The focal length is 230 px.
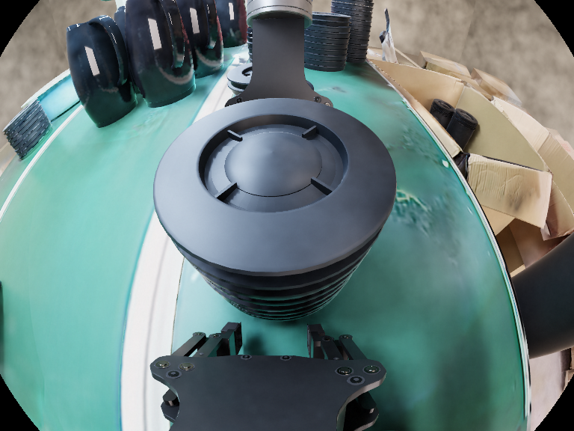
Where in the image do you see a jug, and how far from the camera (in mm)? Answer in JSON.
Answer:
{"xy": [111, 78], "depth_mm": 275}

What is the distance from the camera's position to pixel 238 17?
53.0 centimetres

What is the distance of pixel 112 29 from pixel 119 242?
0.355 metres

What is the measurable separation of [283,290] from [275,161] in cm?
5.3

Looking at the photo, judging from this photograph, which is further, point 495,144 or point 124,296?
point 495,144

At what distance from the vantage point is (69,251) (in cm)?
17.7

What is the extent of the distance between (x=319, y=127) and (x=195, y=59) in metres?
0.457

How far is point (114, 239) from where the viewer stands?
189 millimetres

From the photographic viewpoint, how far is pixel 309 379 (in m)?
0.063

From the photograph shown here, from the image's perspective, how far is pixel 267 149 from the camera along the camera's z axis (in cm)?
9.9

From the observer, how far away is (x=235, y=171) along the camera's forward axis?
0.307 feet

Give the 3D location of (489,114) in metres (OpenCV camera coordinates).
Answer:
(0.795, -0.397, 0.566)

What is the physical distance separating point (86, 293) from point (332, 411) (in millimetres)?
238

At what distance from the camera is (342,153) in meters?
0.102

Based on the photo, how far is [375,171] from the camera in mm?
90

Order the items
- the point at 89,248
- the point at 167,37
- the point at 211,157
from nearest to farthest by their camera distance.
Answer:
the point at 211,157 → the point at 89,248 → the point at 167,37

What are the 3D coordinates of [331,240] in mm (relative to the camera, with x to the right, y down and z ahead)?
(14, 8, 71)

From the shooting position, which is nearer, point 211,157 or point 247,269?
point 247,269
